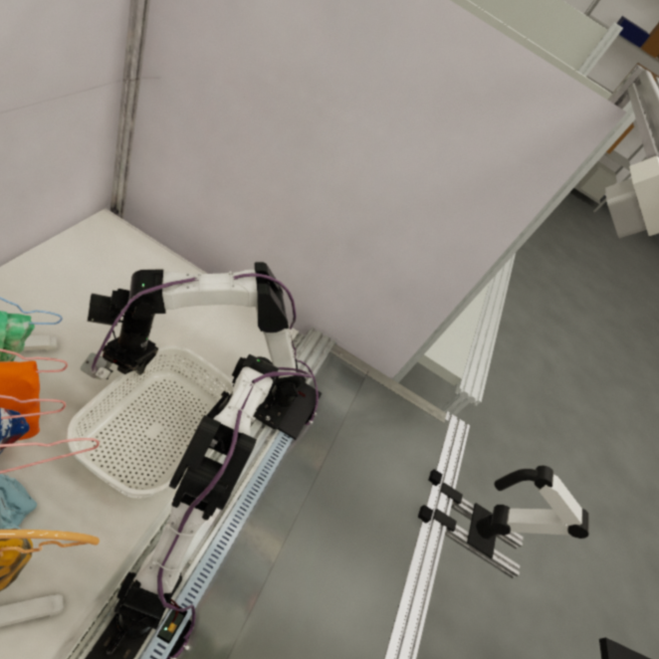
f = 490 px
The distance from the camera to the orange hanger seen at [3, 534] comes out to 606 millimetres.
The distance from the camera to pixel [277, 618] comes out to 988 millimetres.
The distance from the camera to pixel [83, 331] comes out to 1236 millimetres.
